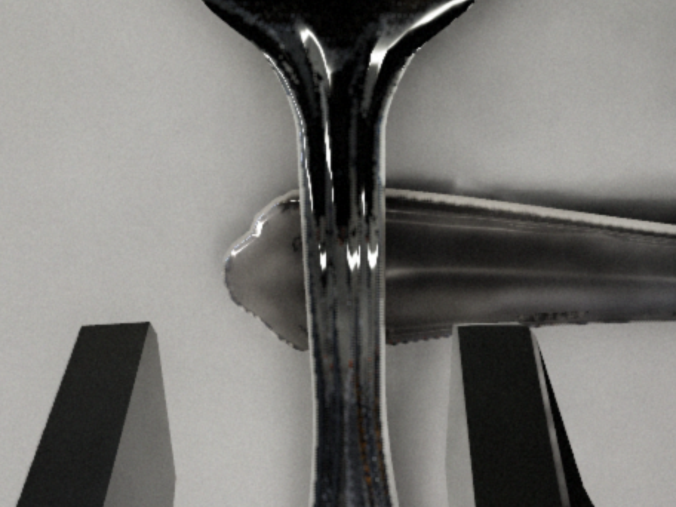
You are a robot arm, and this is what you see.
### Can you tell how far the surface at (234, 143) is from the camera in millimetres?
134 millimetres.

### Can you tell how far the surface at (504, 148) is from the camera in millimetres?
133 millimetres.

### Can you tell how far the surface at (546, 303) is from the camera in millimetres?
142 millimetres.

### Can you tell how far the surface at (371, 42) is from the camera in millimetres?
116 millimetres.

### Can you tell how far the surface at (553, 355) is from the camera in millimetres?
151 millimetres.

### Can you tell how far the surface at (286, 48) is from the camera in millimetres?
116 millimetres.

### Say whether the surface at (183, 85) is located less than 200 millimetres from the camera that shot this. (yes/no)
Yes.

